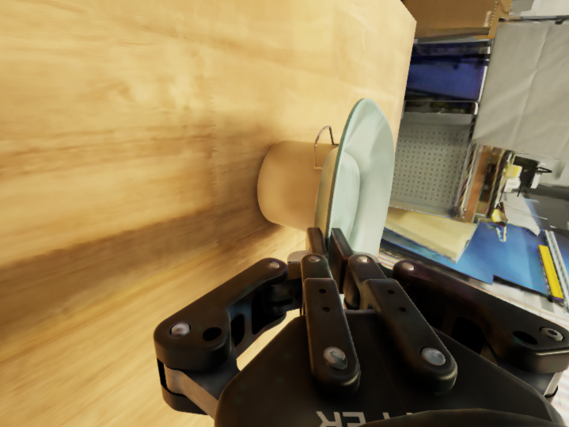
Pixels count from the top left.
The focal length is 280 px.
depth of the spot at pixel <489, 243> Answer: 163.6 cm.
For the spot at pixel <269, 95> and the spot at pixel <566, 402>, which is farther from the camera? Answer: The spot at pixel <566, 402>.
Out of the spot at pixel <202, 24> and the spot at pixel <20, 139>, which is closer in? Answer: The spot at pixel <20, 139>.
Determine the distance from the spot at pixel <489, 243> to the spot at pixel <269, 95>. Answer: 184.2 cm.
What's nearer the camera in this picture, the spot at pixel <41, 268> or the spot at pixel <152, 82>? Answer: The spot at pixel <41, 268>.
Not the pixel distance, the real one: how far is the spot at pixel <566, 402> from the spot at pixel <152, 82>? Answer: 109.0 cm.
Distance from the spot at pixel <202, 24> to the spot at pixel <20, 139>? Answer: 12.9 cm.
